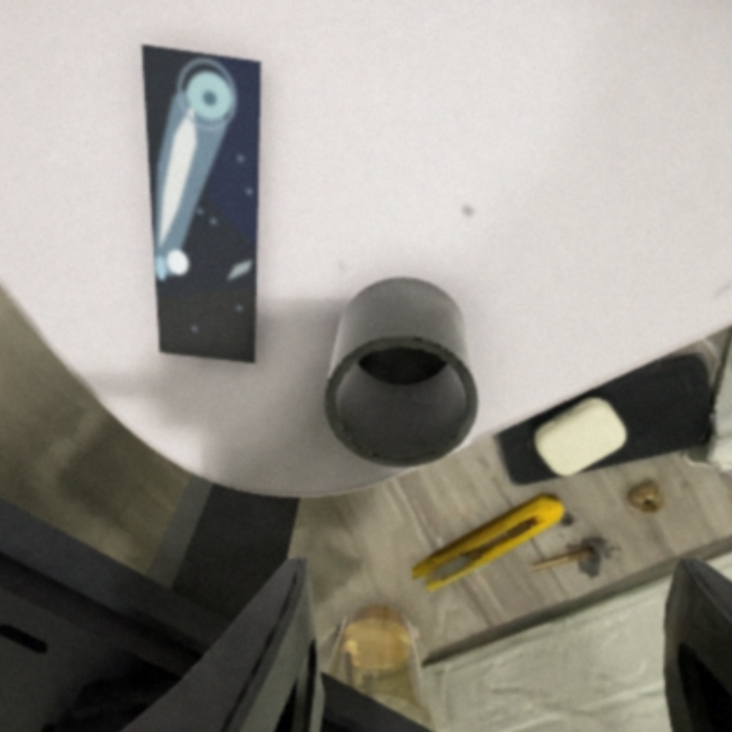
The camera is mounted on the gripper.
1. how much left or right till im lined up with the white earbud case at (590, 429)
right by 110 millimetres
2. Work out where to send the fingers, relative to themselves, to reach the dark rectangular strip at (217, 194).
left by 57 millimetres, up by 41 millimetres, forward by 83 millimetres
3. In gripper coordinates, how is the point at (196, 208) offset from the fingertips?
left by 62 millimetres, up by 38 millimetres, forward by 83 millimetres
